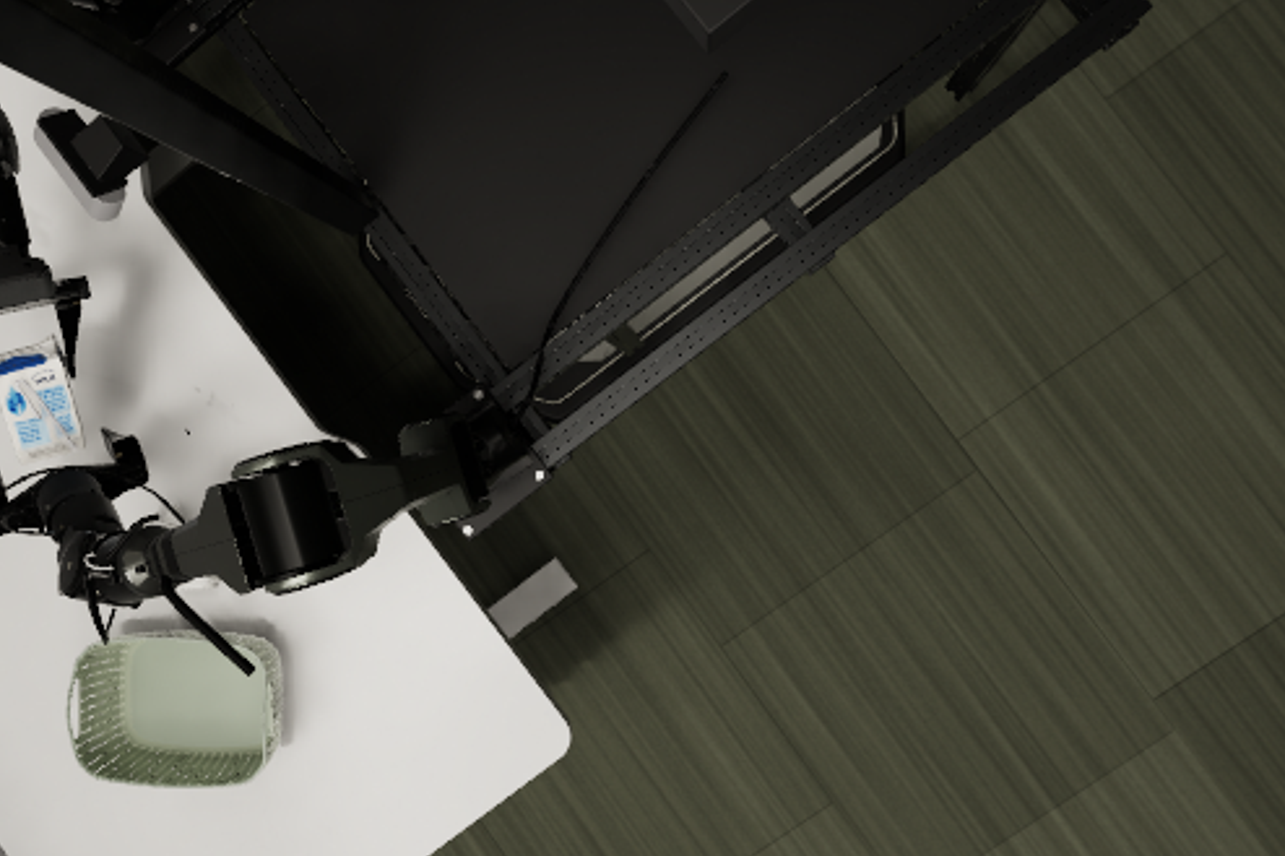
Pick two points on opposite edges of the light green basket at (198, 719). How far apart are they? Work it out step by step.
Actual size ≈ 16.2 cm
Opposite edges: (174, 629), (174, 788)
Size in the image = 788 - 629 = 159 px
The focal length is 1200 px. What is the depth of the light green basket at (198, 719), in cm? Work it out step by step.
Depth = focal length × actual size / size in the image = 1200 × 16.2 / 159 = 122.3 cm
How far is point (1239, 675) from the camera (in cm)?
186.3
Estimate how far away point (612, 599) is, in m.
1.99
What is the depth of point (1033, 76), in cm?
115.8
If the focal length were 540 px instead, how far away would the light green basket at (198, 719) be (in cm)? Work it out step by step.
Depth = focal length × actual size / size in the image = 540 × 16.2 / 159 = 55.0 cm
